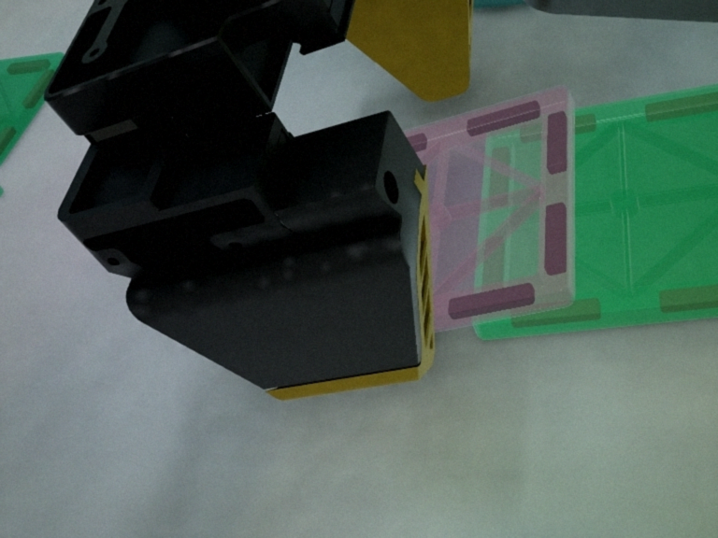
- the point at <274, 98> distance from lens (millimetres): 179
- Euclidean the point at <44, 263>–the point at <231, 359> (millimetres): 150
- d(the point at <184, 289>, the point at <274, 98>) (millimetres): 40
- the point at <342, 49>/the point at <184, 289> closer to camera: point at <184, 289>
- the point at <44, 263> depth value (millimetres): 327
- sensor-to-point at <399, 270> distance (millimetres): 170
